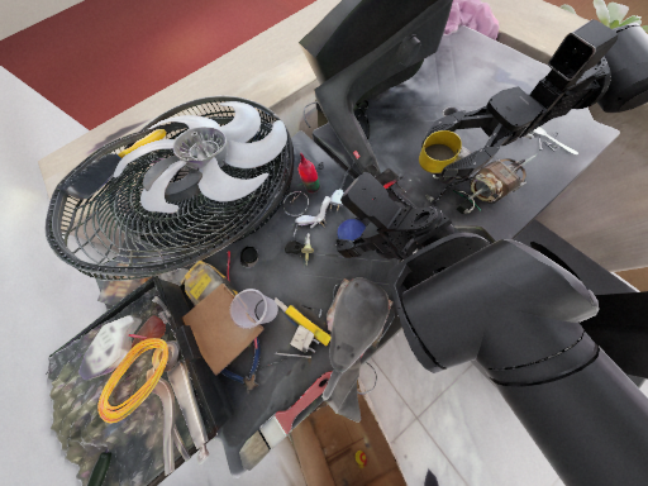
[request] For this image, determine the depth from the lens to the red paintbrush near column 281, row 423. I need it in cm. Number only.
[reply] 39.4
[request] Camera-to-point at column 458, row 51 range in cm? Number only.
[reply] 69.9
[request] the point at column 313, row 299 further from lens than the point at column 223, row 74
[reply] Nope.
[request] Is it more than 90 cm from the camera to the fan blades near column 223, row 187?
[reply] Nope.
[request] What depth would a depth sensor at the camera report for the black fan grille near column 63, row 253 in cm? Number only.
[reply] 40.6
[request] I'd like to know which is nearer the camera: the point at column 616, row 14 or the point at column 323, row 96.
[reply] point at column 323, row 96
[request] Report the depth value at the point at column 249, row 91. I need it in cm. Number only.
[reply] 72.3
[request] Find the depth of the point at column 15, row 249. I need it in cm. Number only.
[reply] 47.6
